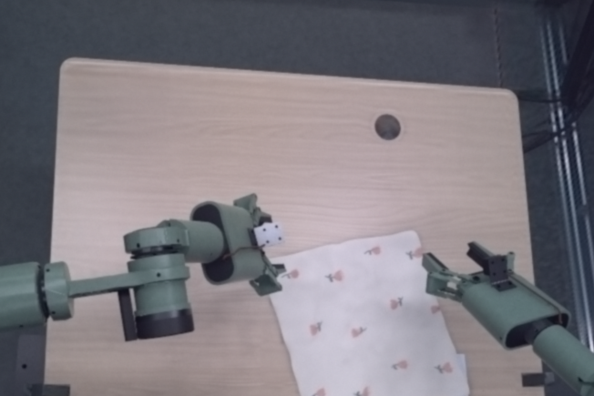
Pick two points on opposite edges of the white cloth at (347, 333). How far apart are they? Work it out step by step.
Real size ≈ 26.6 cm
Edges: (287, 348), (440, 311)
Apparent size = √((440 - 287)² + (348 - 311)²) = 157 px
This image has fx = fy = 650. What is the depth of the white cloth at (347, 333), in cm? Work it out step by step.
Depth = focal length × real size / apparent size = 650 × 26.6 / 157 = 110.1 cm
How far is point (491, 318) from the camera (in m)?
0.84
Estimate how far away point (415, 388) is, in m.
1.04
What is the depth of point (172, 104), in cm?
106.5
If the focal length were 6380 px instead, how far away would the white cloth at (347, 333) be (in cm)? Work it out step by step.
Depth = focal length × real size / apparent size = 6380 × 26.6 / 157 = 1080.9 cm
